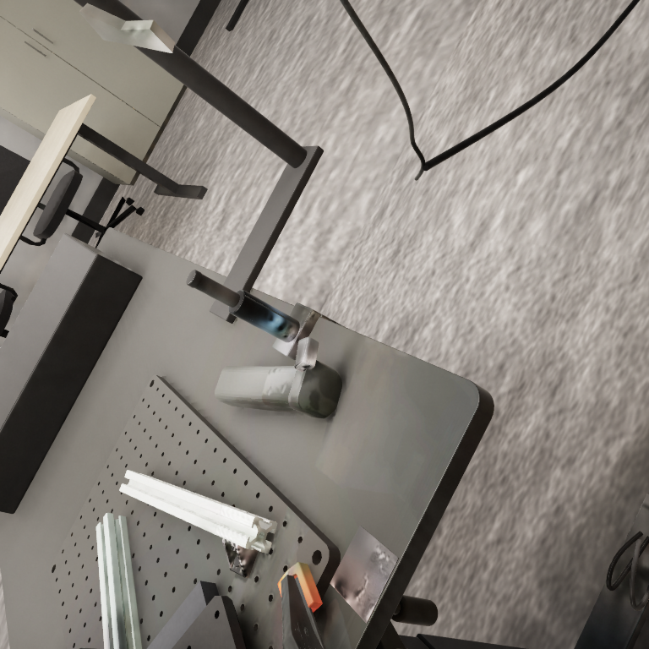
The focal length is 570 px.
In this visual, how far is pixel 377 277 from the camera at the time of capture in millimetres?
1760

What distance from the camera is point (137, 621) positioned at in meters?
0.568

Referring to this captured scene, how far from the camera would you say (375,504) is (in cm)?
43.0

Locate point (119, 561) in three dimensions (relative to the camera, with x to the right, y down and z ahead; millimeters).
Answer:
(-225, 261, 627)

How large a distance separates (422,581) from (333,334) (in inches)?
34.73

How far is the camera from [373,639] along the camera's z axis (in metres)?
0.398

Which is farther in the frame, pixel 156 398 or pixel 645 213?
pixel 645 213

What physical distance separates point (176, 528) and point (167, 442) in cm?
12.0

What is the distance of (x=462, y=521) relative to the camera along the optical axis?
1.211m

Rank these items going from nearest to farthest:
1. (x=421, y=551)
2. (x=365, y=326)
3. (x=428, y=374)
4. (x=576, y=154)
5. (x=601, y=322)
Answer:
(x=421, y=551) → (x=428, y=374) → (x=601, y=322) → (x=576, y=154) → (x=365, y=326)

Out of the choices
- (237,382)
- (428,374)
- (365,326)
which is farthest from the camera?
(365,326)

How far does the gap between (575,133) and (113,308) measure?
117.3cm

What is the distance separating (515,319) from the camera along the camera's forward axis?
4.347 feet

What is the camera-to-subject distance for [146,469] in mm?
693

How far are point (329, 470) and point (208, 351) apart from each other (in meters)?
0.305

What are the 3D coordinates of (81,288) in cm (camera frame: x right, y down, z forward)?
(-41.8, -6.2, 98.1)

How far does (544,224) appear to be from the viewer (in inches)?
54.29

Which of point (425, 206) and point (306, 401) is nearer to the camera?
point (306, 401)

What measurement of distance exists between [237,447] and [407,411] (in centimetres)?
22.3

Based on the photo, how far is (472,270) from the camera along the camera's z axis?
148.5cm

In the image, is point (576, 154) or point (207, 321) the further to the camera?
point (576, 154)

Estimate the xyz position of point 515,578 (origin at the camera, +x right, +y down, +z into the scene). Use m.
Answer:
(0.362, 0.483, 1.083)

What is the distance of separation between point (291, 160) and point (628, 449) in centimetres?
79.7
